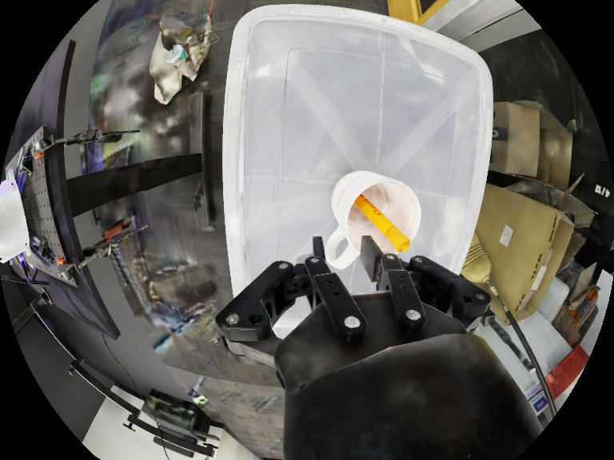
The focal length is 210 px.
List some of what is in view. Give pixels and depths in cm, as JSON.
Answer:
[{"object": "orange marker", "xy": [367, 211], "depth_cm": 25.0}, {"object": "crumpled beige sheet", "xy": [184, 49], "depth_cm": 58.1}]

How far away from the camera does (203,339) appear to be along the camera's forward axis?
132.3 cm

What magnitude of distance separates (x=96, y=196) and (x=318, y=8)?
549 millimetres

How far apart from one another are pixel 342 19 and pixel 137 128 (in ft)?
3.75

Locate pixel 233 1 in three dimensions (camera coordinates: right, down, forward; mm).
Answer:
(-356, -1110, 563)

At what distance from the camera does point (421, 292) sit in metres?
0.12

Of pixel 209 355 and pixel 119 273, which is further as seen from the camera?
pixel 209 355

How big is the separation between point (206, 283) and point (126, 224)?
80.8cm

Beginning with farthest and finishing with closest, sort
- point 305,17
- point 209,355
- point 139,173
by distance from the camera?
point 209,355
point 139,173
point 305,17

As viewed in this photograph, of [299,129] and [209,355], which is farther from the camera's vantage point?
[209,355]

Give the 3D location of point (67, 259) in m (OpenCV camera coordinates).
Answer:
(-0.437, 0.055, 0.208)

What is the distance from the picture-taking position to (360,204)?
26.1 centimetres

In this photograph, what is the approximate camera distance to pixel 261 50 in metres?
0.23

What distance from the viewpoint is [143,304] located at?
123.3 centimetres

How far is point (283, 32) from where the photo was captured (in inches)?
8.51

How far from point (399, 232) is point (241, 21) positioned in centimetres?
37.2

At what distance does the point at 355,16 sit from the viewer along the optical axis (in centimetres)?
19.7

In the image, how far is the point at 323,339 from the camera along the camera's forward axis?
0.240ft
